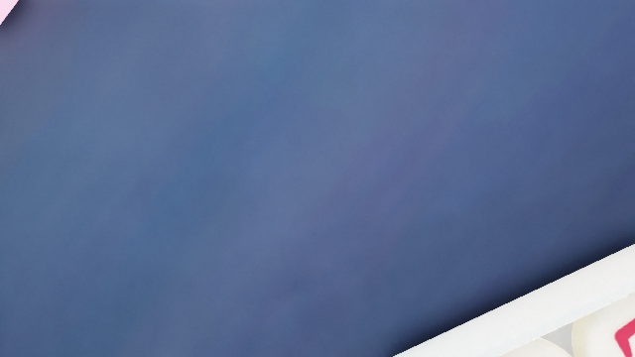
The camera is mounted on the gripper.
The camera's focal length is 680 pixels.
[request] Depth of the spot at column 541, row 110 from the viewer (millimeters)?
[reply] 137 mm
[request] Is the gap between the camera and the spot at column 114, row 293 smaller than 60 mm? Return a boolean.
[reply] false
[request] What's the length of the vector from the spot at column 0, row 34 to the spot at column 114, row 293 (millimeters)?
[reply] 55 mm
